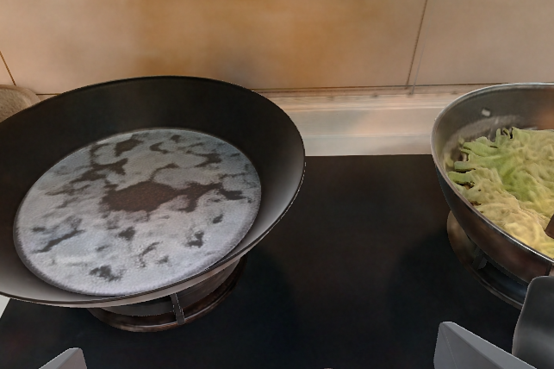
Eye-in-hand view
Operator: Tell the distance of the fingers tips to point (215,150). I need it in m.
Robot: ~0.405 metres
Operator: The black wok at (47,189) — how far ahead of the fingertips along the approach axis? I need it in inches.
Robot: ~13.3 inches
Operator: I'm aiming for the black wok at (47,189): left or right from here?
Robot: left
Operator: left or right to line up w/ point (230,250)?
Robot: left
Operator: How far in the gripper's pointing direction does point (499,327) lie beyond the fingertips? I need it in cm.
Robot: ~24.7 centimetres
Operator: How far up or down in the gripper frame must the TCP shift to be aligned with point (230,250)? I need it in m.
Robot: 0.121 metres down
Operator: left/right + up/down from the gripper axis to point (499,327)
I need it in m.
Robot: 0.242 metres to the right; 0.213 metres down
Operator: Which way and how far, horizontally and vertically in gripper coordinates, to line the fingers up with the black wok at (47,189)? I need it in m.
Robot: 0.223 metres to the left; 0.098 metres down
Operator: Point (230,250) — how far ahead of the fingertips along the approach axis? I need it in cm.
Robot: ~24.7 centimetres
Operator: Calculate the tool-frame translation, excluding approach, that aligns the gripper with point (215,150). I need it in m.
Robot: 0.047 metres to the left; 0.075 metres down
